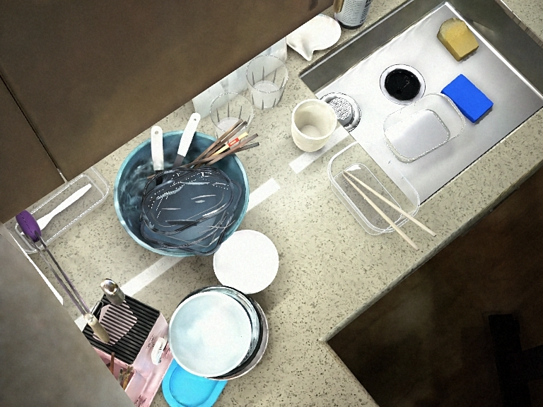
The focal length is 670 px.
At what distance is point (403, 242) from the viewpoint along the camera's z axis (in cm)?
139.3

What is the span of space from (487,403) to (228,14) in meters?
1.805

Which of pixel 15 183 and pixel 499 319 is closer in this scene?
pixel 15 183

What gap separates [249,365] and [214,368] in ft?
0.256

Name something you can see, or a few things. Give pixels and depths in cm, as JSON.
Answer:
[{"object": "small light blue bowl", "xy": [223, 340], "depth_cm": 125.4}, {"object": "clear container", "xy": [428, 121], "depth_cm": 166.4}]

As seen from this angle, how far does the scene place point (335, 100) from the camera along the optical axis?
1641mm

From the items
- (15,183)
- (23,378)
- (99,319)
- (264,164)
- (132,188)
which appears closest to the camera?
(23,378)

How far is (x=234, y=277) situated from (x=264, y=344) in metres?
0.146

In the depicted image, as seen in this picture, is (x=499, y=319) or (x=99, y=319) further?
(x=499, y=319)

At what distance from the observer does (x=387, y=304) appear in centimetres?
222.6

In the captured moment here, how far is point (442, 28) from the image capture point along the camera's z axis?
5.679 feet

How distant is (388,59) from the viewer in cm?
172.2

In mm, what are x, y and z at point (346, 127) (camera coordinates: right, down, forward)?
(184, -186, 1645)

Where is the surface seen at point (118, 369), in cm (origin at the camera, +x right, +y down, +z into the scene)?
(-28.5, 31.0, 125.2)

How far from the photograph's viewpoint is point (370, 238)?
4.565 feet

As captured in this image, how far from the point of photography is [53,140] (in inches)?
26.65

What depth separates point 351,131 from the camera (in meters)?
1.644

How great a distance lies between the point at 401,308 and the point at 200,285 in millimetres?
1072
